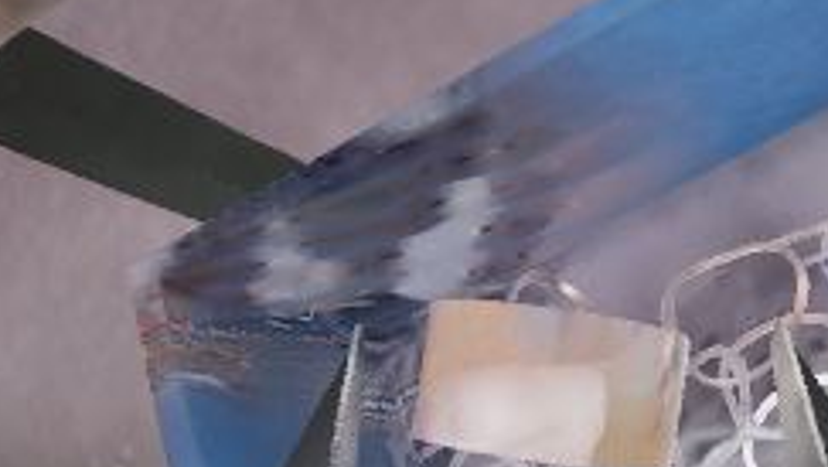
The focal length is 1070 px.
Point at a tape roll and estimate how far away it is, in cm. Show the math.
Position in the image: (475, 345)
Edge pixels: (423, 367), (681, 404)
Apparent size = √((681 − 423)² + (404 − 367)²) = 261 px
Actual size ≈ 9.7 cm
Depth = focal length × actual size ÷ apparent size = 1070 × 9.7 ÷ 261 = 39.8 cm
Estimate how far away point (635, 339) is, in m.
0.37
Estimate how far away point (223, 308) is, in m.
0.49
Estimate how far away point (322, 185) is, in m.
0.43
